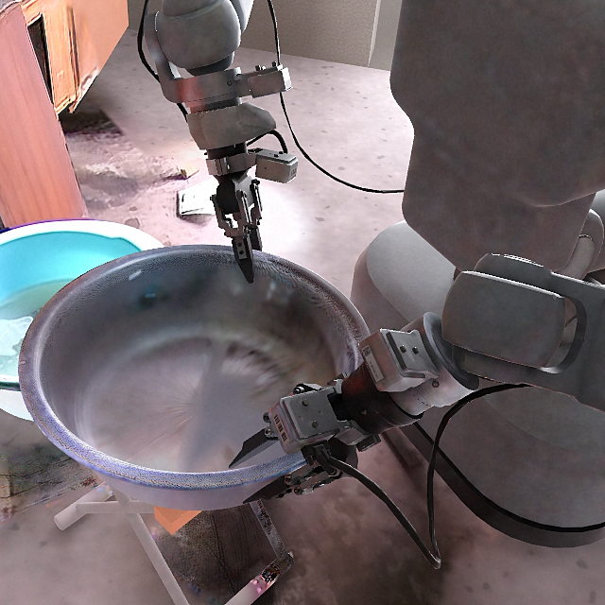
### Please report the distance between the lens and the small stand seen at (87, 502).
111.2 cm.

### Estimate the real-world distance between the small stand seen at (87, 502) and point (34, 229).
52.7 cm.

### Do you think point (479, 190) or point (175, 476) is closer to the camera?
Point (175, 476).

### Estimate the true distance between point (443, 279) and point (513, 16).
53.2 cm.

